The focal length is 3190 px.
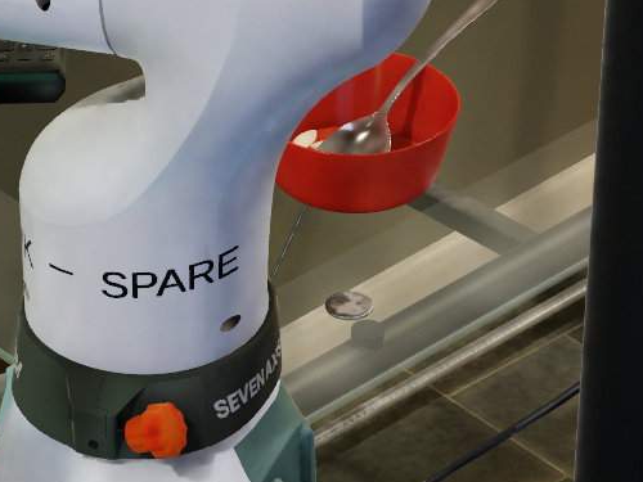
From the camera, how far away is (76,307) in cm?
138.8

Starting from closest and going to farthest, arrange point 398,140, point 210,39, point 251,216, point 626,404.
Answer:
point 626,404, point 210,39, point 251,216, point 398,140

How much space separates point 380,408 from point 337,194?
106.6 centimetres

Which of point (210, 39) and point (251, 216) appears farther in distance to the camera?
point (251, 216)

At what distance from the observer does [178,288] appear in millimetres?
1376

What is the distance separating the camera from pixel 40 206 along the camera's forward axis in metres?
1.38

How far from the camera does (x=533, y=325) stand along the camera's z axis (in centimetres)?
296.2

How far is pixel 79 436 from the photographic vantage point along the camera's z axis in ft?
4.59

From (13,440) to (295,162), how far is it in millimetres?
397

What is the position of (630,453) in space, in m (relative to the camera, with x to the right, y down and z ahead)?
(0.101, 0.070, 1.047)

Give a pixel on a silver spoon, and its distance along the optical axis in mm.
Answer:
(367, 136), 1843 mm

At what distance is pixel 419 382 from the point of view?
2.87 metres

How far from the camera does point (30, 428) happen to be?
4.681ft

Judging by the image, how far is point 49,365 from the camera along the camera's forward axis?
1411 millimetres

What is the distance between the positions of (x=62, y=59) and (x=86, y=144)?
537mm

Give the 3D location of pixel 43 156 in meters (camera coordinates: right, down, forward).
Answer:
(-0.121, -0.037, 1.388)

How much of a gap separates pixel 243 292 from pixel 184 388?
0.163 feet

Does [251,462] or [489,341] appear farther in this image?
[489,341]
